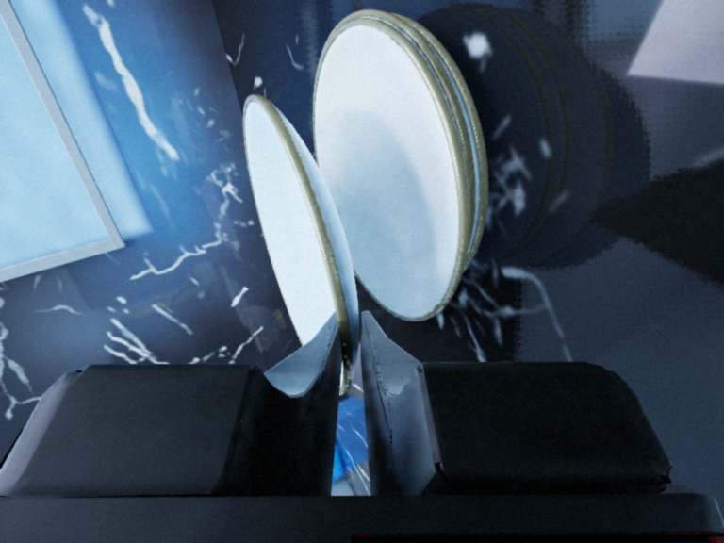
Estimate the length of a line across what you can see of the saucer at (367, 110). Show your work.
Real span ≈ 13.2 cm
Edges: (344, 23), (442, 309)
Apparent span = √((442 − 344)² + (309 − 23)²) = 302 px
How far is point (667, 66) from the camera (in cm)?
10.3
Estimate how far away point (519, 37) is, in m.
0.136
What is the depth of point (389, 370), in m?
0.084
